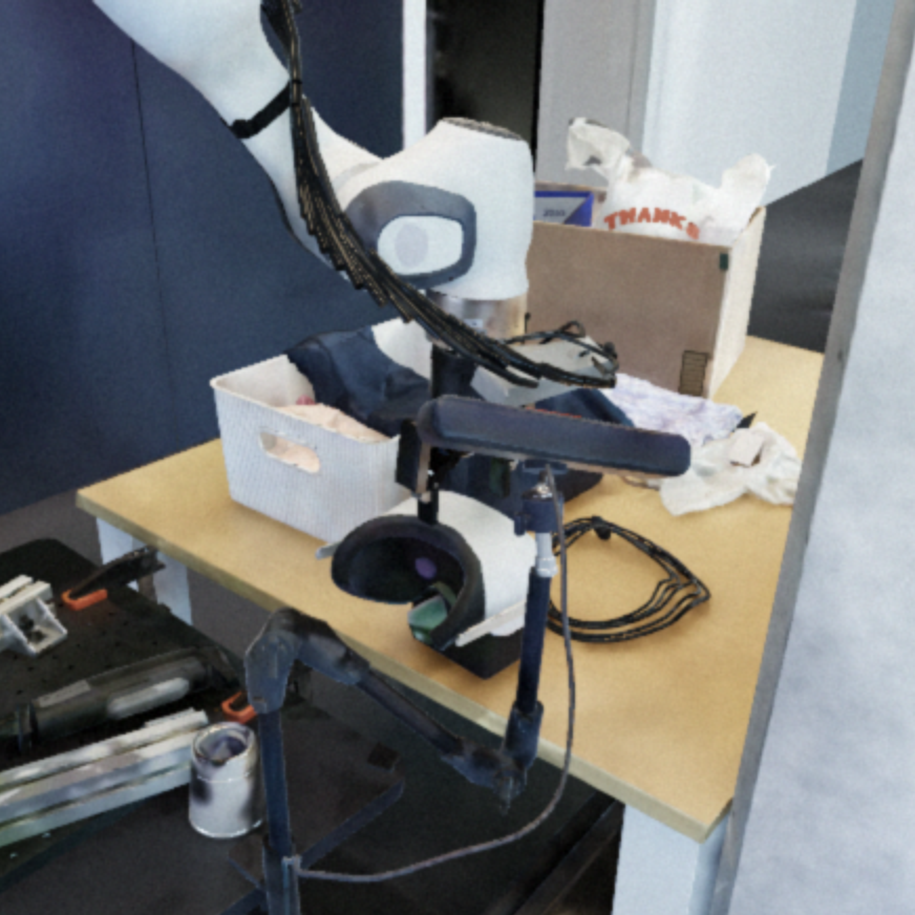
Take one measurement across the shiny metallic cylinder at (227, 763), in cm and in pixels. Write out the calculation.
Actual size ≈ 8.9 cm
Edge pixels: (227, 721), (227, 837)
Size in pixels = 837 − 721 = 116 px
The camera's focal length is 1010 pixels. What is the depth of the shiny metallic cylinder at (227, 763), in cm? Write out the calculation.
Distance from the camera = focal length × actual size / size in pixels = 1010 × 8.9 / 116 = 77.5 cm
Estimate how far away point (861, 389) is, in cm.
64.3
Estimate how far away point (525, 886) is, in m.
1.334
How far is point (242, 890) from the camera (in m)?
0.758
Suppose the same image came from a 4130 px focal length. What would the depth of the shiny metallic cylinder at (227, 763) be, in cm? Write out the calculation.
Distance from the camera = focal length × actual size / size in pixels = 4130 × 8.9 / 116 = 316.9 cm
